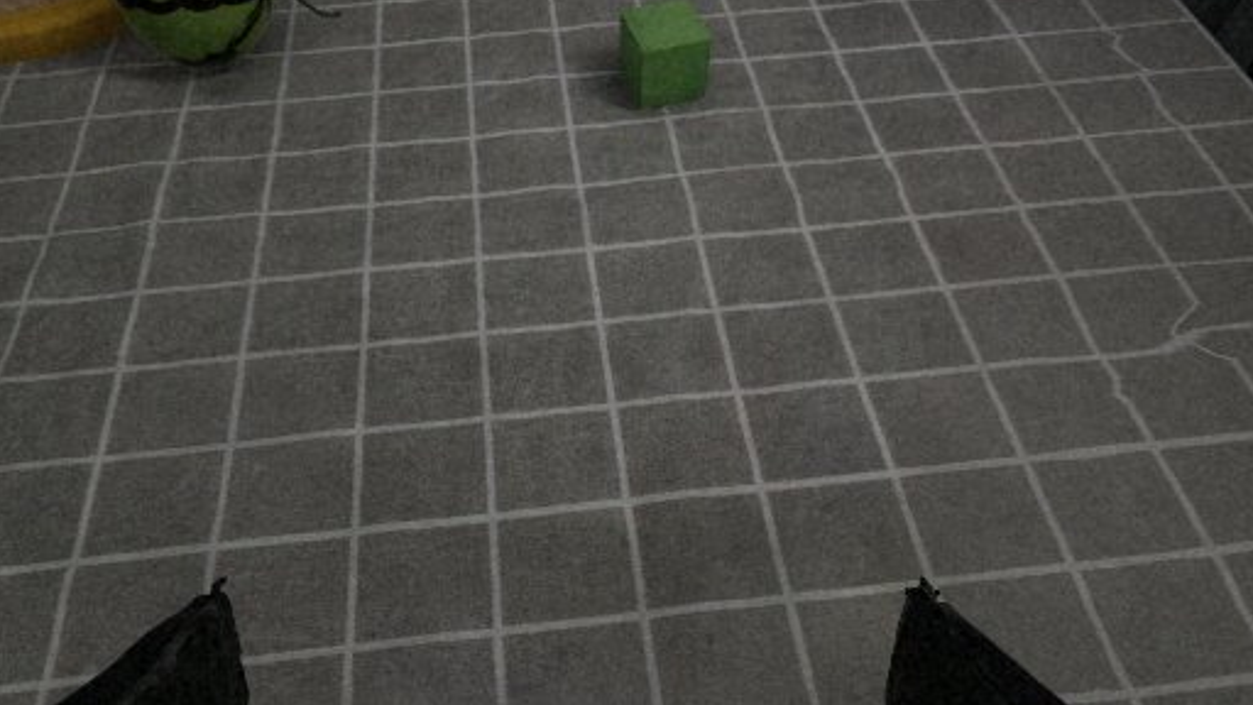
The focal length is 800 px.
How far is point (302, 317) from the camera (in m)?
0.327
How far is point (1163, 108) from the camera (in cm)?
38.2
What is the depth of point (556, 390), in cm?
30.5
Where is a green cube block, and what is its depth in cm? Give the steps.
Position in the image: (647, 45)
Edges: (655, 2), (676, 104)
Apparent size = √((676 − 655)² + (104 − 2)²) = 104 px
Real size ≈ 4.8 cm
Distance = focal length × real size / apparent size = 800 × 4.8 / 104 = 36.9 cm
